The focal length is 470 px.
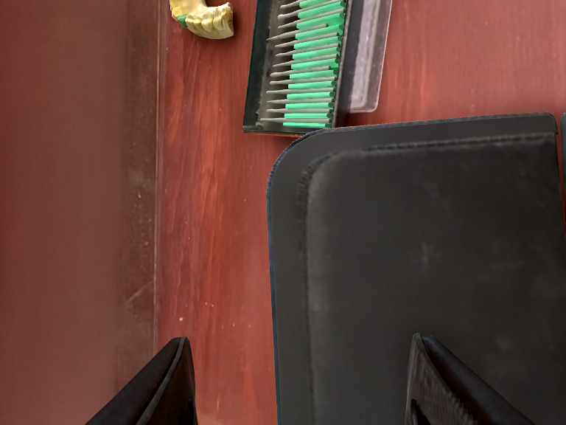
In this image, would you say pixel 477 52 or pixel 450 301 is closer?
pixel 450 301

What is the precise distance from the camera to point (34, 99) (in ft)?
0.914

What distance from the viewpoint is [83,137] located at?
0.299m

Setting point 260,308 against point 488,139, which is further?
point 260,308

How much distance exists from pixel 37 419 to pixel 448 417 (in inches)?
11.12

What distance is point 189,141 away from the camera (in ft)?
1.016

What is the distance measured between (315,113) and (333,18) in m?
0.040

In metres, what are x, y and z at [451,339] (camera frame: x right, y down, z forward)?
(0.049, 0.037, 0.138)

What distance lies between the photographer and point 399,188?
0.142m

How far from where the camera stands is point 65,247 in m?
0.291

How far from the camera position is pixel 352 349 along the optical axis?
0.461 ft

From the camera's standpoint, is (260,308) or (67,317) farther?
(67,317)

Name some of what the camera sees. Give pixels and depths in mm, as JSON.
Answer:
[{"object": "pointed grey rod", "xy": [310, 59], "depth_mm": 212}, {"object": "yellow dental cast", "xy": [214, 21], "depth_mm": 272}]

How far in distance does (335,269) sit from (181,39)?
0.776ft

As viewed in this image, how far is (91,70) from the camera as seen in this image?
0.303m

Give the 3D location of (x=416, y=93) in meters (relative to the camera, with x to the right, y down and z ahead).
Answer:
(0.055, -0.049, 0.195)

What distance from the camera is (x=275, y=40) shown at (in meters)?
0.238

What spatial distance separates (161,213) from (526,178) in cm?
24.9
